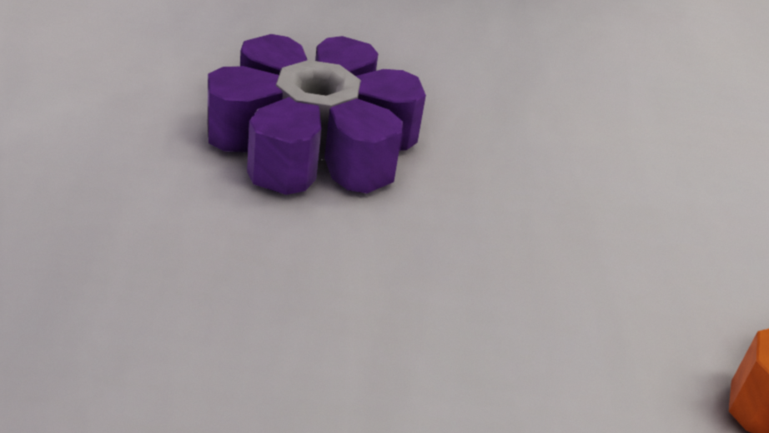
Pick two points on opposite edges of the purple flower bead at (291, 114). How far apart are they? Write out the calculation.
Physical size ≈ 4.5 cm
Edges: (207, 114), (422, 114)
Size in pixels = 422 − 207 = 215 px
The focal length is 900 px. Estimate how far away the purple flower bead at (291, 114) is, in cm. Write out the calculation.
Depth = focal length × physical size ÷ size in pixels = 900 × 4.5 ÷ 215 = 18.8 cm
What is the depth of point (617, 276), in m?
0.175
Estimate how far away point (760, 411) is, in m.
0.143
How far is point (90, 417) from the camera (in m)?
0.131
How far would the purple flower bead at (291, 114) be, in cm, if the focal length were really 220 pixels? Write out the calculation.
Depth = focal length × physical size ÷ size in pixels = 220 × 4.5 ÷ 215 = 4.6 cm
